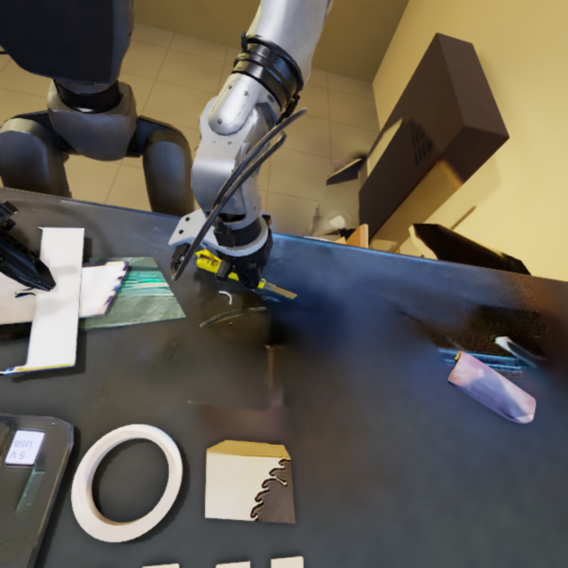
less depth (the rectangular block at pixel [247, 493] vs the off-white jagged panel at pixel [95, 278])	the rectangular block
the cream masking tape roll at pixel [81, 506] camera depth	0.298 m
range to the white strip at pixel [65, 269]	0.402 m
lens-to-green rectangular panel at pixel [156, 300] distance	0.421 m
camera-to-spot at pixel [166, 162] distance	0.619 m
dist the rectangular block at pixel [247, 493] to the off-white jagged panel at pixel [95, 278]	0.308 m
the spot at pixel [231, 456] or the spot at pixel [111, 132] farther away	the spot at pixel [111, 132]
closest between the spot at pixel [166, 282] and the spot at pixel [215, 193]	the spot at pixel [215, 193]
